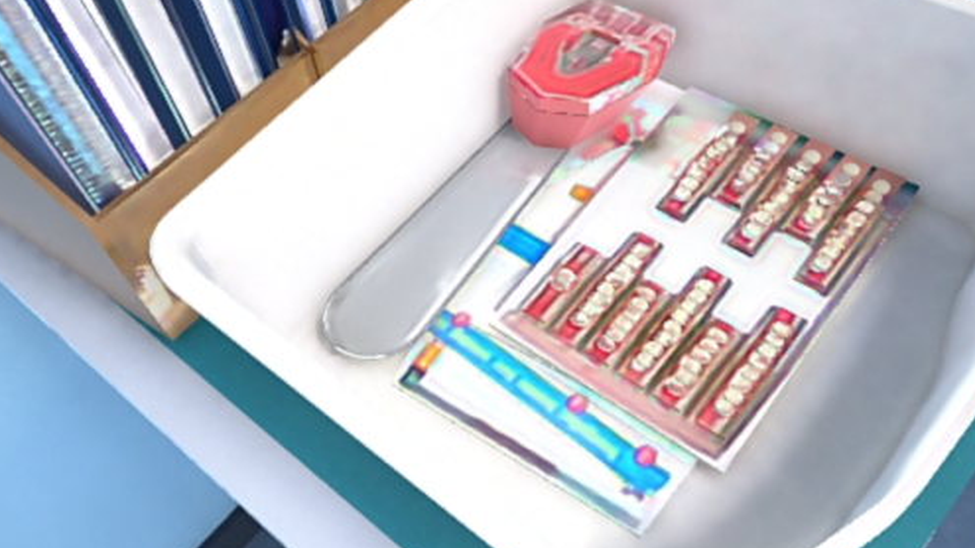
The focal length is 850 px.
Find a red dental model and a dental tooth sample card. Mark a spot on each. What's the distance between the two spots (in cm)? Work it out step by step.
Red dental model: pixel (605, 40), depth ≈ 48.2 cm
Dental tooth sample card: pixel (757, 271), depth ≈ 43.5 cm
Offset in the image plane ≈ 15.1 cm
Depth offset = 48.2 - 43.5 = 4.7 cm
Straight-line distance = √(offset in the image plane² + depth offset²) = √(15.1² + 4.7²) = 15.8 cm
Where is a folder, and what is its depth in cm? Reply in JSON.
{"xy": [73, 26], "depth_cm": 33.7}
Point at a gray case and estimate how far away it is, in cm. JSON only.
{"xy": [416, 269], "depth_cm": 46.3}
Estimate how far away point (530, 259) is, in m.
0.461
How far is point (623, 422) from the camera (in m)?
0.408
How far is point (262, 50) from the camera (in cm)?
42.4
